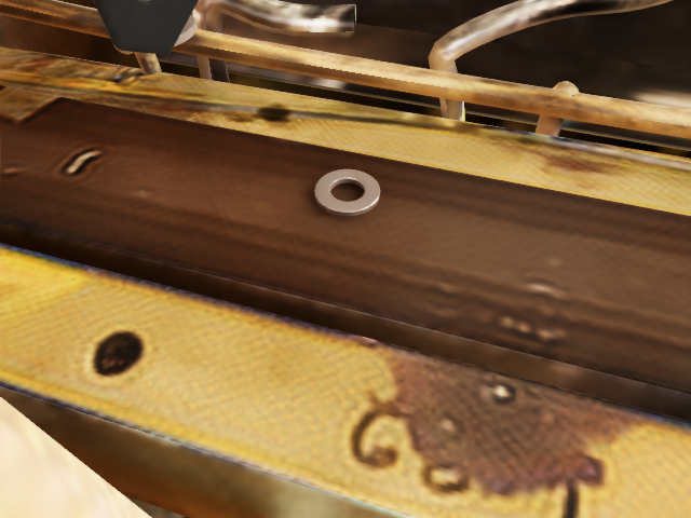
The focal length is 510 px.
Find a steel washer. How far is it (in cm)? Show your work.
Pixel: (358, 178)
Opposite edges: (314, 192), (379, 192)
Size in the image = 379 - 314 = 65 px
Actual size ≈ 2.3 cm
Depth = focal length · actual size / size in the image = 510 · 2.3 / 65 = 18.0 cm
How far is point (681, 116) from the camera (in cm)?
19.1
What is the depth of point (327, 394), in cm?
13.8
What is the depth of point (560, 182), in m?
0.200
